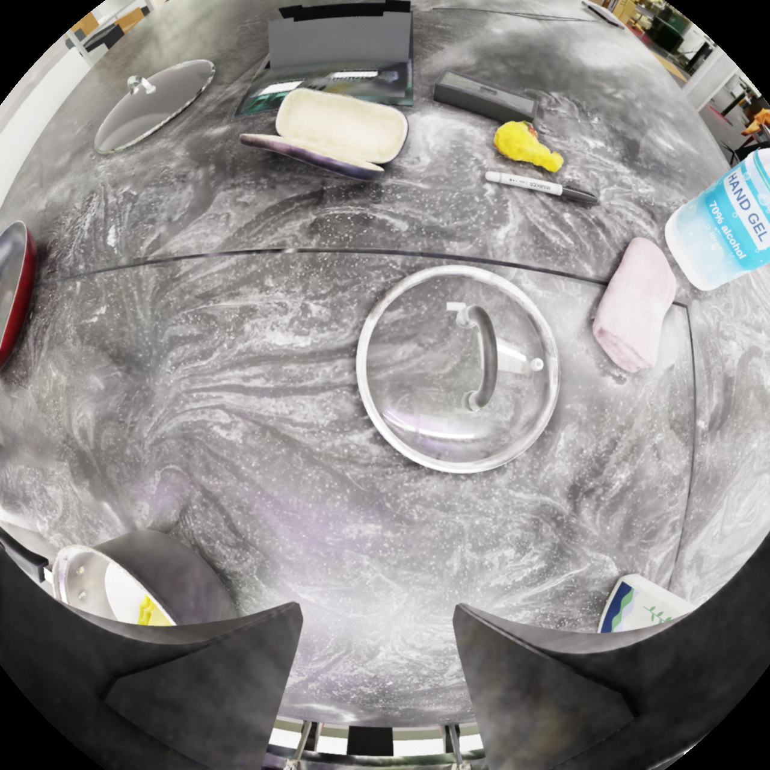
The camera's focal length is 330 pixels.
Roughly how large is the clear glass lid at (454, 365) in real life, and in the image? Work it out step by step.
Actual span ~ 16.9 cm
Edges: (383, 294), (532, 443)
Span in pixels = sqrt((532 - 383)**2 + (443 - 294)**2) = 211 px
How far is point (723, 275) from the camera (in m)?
0.22
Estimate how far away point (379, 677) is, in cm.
23.3
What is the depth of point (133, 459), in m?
0.25
